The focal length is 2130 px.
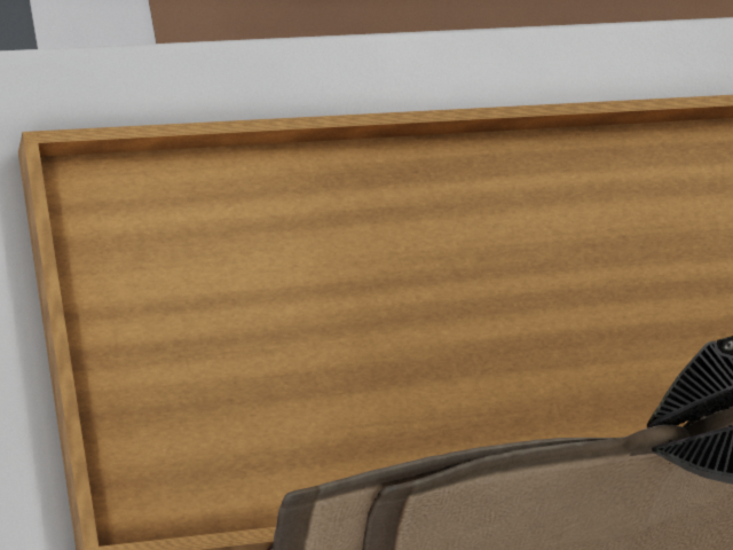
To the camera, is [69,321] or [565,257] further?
[565,257]

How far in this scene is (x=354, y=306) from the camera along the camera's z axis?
1255 mm

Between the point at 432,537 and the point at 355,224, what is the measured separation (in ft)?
0.833

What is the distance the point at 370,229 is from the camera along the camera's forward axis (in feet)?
4.198

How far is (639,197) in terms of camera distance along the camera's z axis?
1.338 meters

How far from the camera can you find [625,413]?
4.167ft

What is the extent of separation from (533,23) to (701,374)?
1314 millimetres

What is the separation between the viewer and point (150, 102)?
1.288 metres

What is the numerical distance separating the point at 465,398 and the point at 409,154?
0.162 metres

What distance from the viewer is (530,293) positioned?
1.289m

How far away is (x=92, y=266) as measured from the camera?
1.223m

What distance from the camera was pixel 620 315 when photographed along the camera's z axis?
129.8cm

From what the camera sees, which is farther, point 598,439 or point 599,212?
point 599,212

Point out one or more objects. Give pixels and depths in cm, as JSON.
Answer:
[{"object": "wooden tray wall", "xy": [526, 115], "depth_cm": 132.2}]

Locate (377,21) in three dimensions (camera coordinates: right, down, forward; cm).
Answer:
(1.2, -27.4, 230.1)

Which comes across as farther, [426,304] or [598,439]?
[426,304]

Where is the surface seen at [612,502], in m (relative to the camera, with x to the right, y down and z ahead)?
(0.128, 0.118, 1.111)

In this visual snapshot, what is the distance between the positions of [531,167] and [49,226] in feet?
1.014
